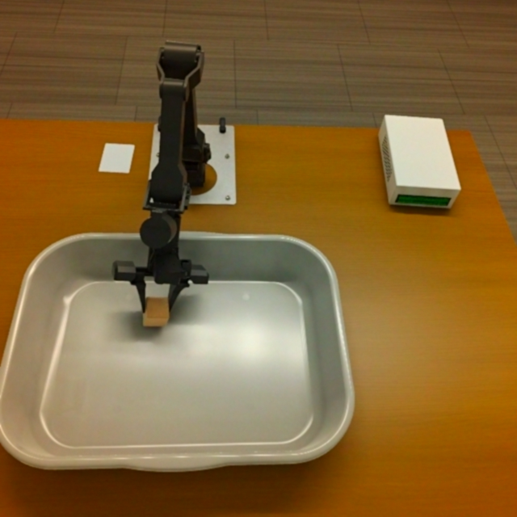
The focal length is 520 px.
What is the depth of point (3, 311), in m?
1.092
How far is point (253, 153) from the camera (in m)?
1.414
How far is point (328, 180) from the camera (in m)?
1.374
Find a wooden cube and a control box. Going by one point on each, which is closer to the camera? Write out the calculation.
Wooden cube: at (157, 311), depth ≈ 104.6 cm
Control box: at (420, 167), depth ≈ 131.7 cm
Compare the depths: 104.6 < 131.7
Answer: wooden cube
